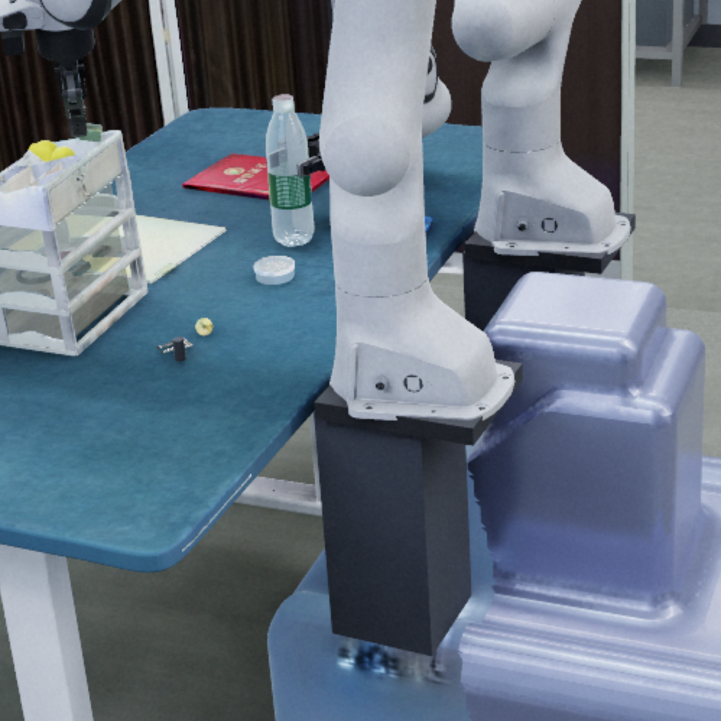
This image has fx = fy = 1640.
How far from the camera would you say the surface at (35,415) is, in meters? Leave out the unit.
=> 2.02
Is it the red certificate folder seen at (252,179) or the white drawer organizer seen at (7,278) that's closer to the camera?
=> white drawer organizer
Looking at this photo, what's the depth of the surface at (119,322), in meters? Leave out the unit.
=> 2.24
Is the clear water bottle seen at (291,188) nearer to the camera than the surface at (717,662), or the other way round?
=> surface at (717,662)
